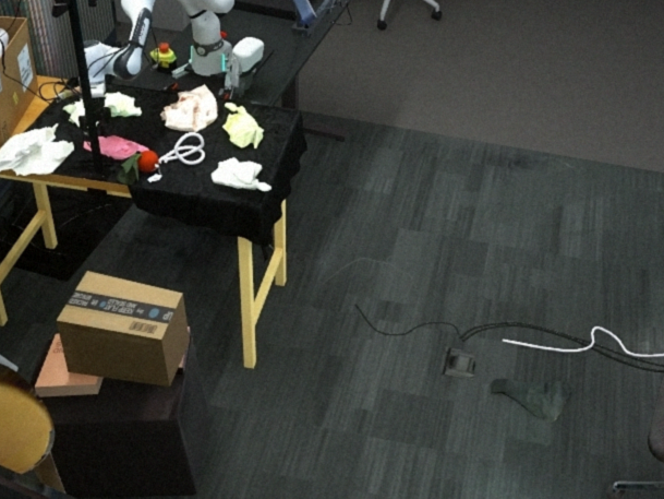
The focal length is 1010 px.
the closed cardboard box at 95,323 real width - 0.43 m.
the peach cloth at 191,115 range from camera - 3.78 m.
